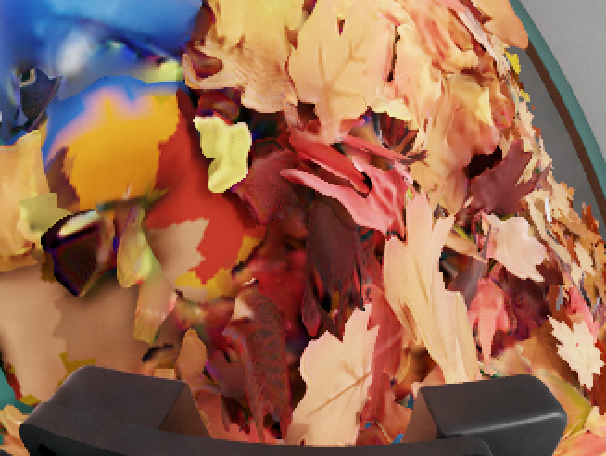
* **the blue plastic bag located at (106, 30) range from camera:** 139 mm.
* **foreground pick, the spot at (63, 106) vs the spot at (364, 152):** The spot at (63, 106).
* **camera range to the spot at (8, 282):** 142 mm.
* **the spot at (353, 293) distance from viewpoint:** 165 mm.
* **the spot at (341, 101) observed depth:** 210 mm.
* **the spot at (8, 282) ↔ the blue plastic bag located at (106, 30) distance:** 125 mm.
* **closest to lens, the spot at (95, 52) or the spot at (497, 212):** The spot at (95, 52).
